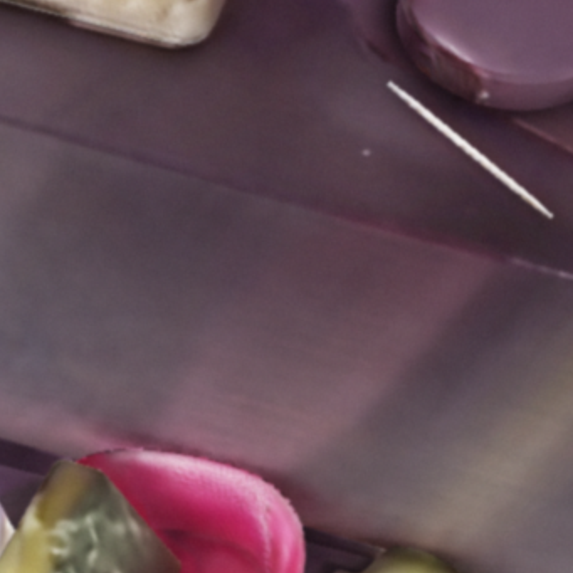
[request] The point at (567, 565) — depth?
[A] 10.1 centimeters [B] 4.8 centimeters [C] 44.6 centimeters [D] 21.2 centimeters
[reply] [C] 44.6 centimeters
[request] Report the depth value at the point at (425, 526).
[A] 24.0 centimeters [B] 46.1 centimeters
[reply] [B] 46.1 centimeters
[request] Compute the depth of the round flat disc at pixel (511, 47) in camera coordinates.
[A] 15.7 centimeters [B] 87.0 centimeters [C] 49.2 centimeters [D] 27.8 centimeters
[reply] [D] 27.8 centimeters
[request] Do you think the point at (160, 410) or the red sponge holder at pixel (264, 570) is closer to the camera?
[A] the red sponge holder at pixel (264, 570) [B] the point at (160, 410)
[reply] [B] the point at (160, 410)
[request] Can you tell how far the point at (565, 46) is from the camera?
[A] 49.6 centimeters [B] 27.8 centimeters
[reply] [B] 27.8 centimeters
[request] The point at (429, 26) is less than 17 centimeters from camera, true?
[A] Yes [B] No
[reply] [B] No
